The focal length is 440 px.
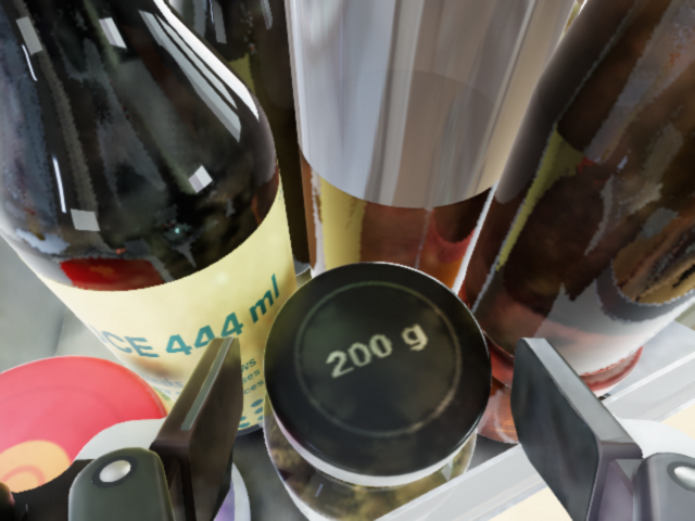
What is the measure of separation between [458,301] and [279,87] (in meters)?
0.09

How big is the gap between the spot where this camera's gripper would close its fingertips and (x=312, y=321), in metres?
0.02

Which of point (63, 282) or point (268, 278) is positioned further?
point (268, 278)

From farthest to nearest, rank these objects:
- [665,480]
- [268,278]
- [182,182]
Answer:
1. [268,278]
2. [182,182]
3. [665,480]

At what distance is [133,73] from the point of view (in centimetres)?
7.5

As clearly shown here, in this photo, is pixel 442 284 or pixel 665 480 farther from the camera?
pixel 442 284

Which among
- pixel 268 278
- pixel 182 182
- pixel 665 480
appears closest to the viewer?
pixel 665 480

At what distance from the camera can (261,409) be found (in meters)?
0.17

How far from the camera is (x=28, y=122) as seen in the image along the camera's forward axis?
7.3 cm

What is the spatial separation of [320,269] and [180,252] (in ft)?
0.33

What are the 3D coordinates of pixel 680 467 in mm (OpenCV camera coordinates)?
(48, 30, 65)

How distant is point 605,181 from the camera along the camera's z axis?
81 mm

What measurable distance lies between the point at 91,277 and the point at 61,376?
0.119 feet

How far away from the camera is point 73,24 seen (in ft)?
0.22

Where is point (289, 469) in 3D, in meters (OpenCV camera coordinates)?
(-0.017, 0.061, 0.130)

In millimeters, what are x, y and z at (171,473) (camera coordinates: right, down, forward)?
(-27, 33, 69)

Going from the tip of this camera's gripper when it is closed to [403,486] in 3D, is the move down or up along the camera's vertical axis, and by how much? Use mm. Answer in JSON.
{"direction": "down", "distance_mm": 39}

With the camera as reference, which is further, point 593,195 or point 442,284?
point 442,284

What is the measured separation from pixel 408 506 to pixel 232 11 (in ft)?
0.44

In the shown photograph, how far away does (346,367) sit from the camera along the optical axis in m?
0.11

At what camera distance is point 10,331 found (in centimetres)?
18.0

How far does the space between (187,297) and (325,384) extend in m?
0.04

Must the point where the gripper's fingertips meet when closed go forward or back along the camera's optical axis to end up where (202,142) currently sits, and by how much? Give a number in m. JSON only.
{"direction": "back", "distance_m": 0.031}

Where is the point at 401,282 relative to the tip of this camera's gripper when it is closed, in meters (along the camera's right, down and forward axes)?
(0.007, -0.018, 0.010)

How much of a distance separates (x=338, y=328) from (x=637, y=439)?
2.65 inches

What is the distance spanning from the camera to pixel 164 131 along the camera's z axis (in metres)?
0.08

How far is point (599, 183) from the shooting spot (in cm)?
8.2
